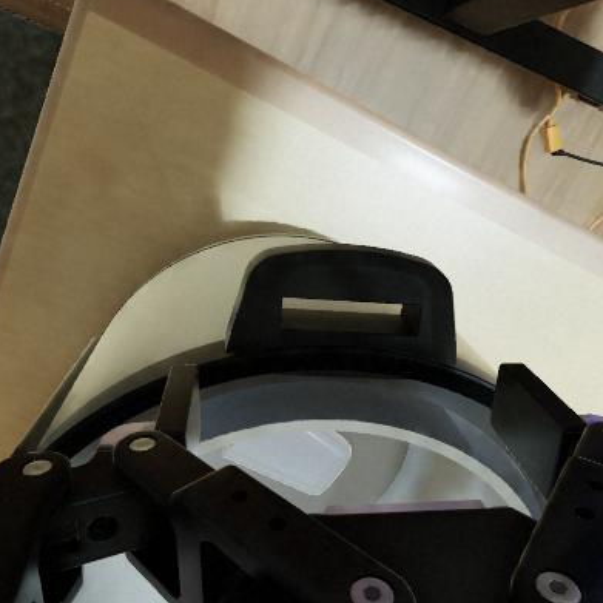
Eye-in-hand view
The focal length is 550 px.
In tool terms, how much left/right and up/down until the tool tip points at the spot at (77, 59)? In meters, please. No need to be exact. Digits only. Positive means right and down. (-0.13, -0.11)
What distance along the pointing axis separates the jaws from the spot at (77, 59)? In meters, please. No need to be exact. Digits only. 0.24
